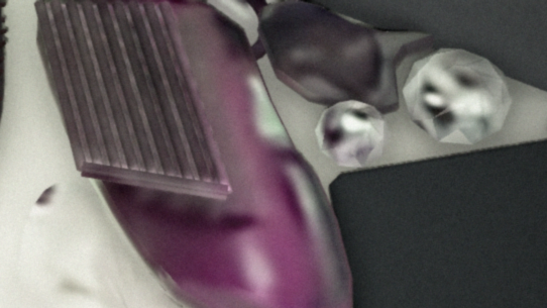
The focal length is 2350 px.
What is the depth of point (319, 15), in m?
0.892
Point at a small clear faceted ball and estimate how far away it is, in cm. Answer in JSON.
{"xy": [341, 138], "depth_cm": 87.5}
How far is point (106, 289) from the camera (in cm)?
85.2
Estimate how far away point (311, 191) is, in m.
0.859
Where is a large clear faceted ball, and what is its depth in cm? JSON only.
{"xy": [455, 108], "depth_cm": 88.2}
